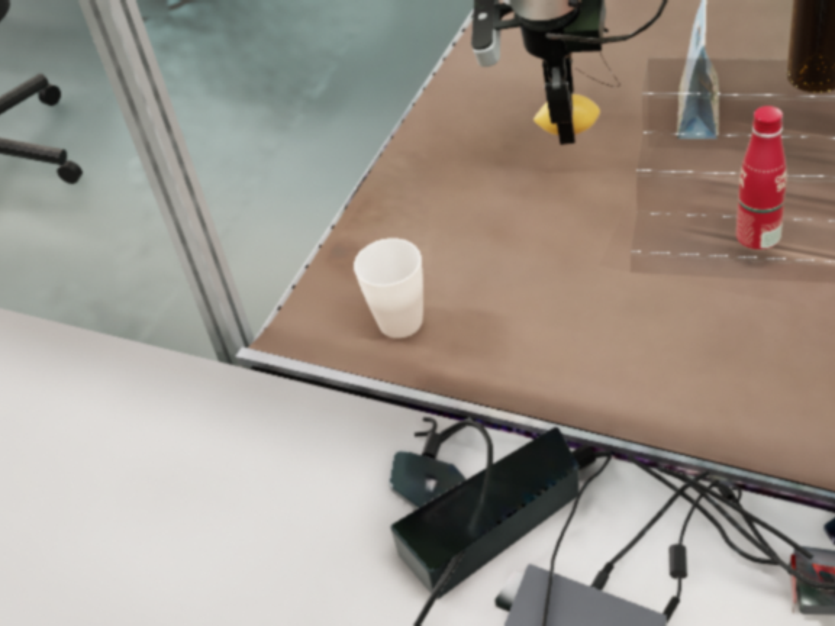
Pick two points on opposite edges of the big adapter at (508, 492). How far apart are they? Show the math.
Real size ~ 20.9 cm
Edge pixels: (408, 566), (569, 448)
Size in the image = sqrt((569 - 408)**2 + (566 - 448)**2) = 200 px
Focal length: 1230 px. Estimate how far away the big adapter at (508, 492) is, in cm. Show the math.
Distance = focal length * real size / size in the image = 1230 * 20.9 / 200 = 128.5 cm
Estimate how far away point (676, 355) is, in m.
1.441
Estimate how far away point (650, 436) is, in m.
1.354
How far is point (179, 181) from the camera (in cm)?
136.2
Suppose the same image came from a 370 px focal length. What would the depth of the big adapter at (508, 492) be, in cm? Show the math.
Distance = focal length * real size / size in the image = 370 * 20.9 / 200 = 38.7 cm
